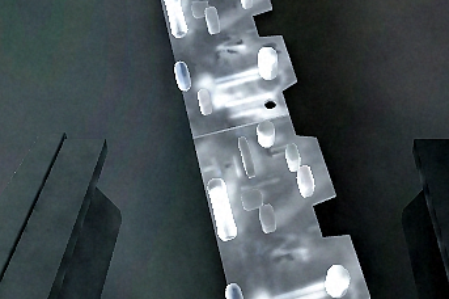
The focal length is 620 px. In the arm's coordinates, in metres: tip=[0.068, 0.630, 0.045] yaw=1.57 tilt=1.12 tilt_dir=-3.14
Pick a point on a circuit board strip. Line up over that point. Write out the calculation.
Circuit board strip: at (216, 19)
Going straight down, the gripper lands at: (267, 261)
Error right in the picture ≈ -0.018 m
Error up in the picture ≈ 0.084 m
Picture right, in the arm's axes = (cos(yaw), sin(yaw)) = (cos(1.57), sin(1.57)) = (0.001, 1.000)
Picture up, in the arm's axes = (-sin(yaw), cos(yaw)) = (-1.000, 0.001)
Move = error right × picture right + error up × picture up = -0.018 × (0.001, 1.000) + 0.084 × (-1.000, 0.001) = (-0.084, -0.018) m
New position = tip + move = (0.068, 0.630) + (-0.084, -0.018) = (-0.016, 0.612) m
Length of the move = √((-0.084)² + (-0.018)²) = 0.086 m
Lined up already (within 0.02 m)? 0.086 ≥ 0.02, so no
